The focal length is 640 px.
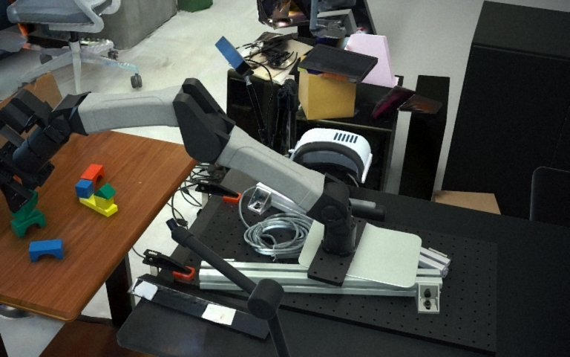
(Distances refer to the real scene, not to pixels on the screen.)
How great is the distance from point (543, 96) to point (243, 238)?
4.734 ft

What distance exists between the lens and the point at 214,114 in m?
1.141

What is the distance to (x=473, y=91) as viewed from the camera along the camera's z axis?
2359 millimetres

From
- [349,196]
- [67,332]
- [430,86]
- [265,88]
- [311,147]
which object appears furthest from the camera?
[430,86]

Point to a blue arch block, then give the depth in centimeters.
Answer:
(38, 245), 124.1 centimeters

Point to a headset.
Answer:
(316, 152)

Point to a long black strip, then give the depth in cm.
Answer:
[162,291], 120.8 cm

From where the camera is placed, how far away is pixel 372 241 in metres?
1.281

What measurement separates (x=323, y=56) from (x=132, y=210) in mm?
1168

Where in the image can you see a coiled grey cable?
(286, 220)

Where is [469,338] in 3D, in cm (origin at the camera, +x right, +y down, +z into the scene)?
(32.9, 28.4, 113.6)

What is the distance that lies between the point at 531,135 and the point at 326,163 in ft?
4.066

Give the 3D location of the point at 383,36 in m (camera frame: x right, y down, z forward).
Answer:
(0.382, -0.550, 2.476)

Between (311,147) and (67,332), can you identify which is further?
(67,332)

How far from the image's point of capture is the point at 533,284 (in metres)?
1.270

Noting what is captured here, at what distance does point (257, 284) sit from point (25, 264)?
0.562 metres

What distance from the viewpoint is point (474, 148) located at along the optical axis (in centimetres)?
248.2

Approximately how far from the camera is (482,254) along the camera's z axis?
1322 mm

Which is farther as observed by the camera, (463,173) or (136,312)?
(463,173)

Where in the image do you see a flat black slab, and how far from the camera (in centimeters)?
(332, 58), 231.6 centimeters

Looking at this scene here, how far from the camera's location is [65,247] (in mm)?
1285

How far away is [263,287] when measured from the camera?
0.911m
